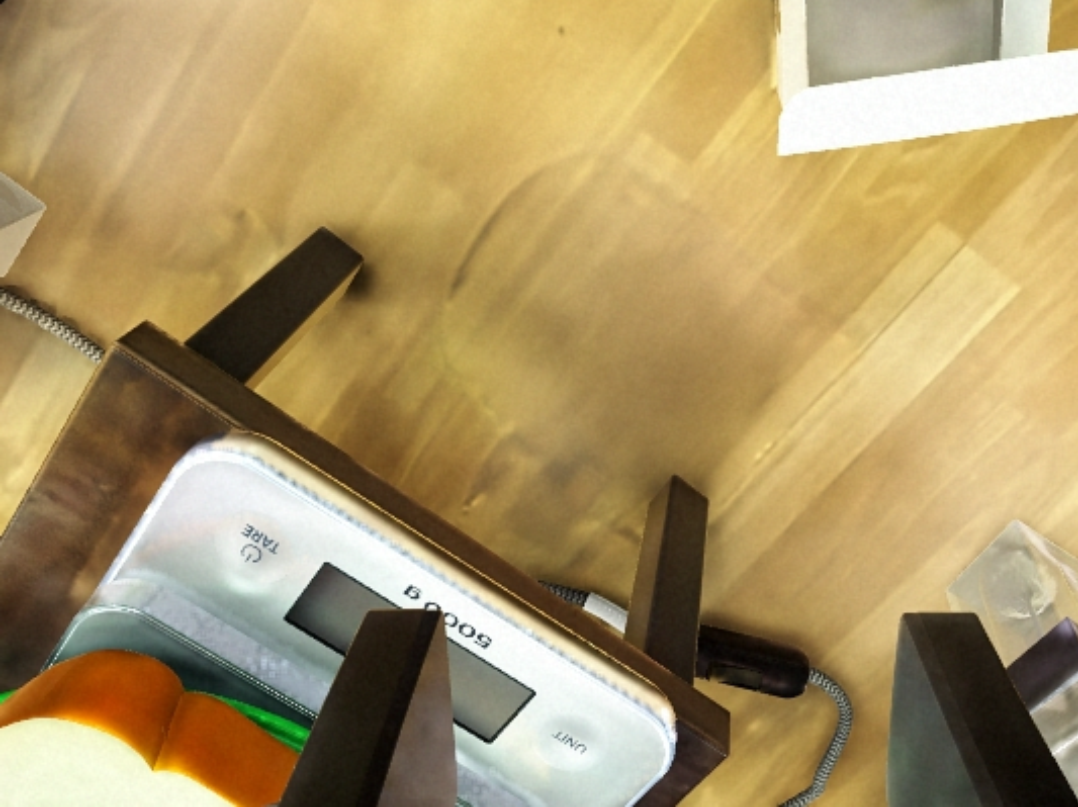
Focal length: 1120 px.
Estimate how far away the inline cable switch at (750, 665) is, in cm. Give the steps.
True size ≈ 2.2 cm
Edge pixels: (745, 689), (757, 637)
Apparent size = √((757 − 745)² + (689 − 637)²) = 53 px
Distance from the camera = focal length × true size / apparent size = 1120 × 2.2 / 53 = 46.5 cm
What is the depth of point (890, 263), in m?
0.403
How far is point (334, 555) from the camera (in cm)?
27.7
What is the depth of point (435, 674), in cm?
9.9
